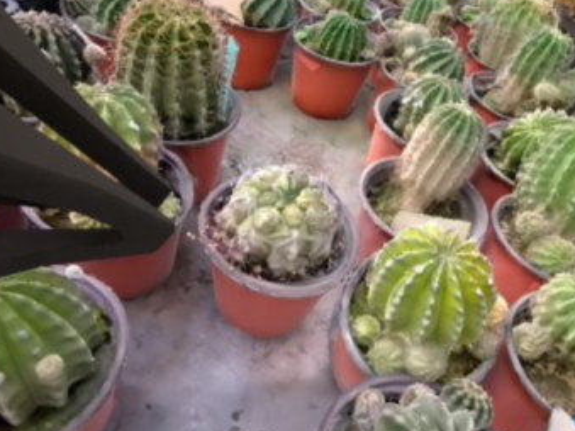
Distance of pixel <390, 44> from the lens (millimeters)? Format: JSON
=> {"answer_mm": 542}
Now find how far pixel <265, 85> is from the potted cactus at <255, 206>. Measure in millimeters. Format: JSON
=> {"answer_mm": 354}
Tell me how far it is between pixel <250, 46> and pixel <390, 44>. Measure in millimeters. Format: JSON
=> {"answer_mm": 170}
Camera distance of pixel <182, 350> (millimeters)? Format: JSON
=> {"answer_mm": 355}
Pixel <182, 350> and pixel <44, 60>: distance (millimeters)? Format: JSON
=> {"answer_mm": 274}
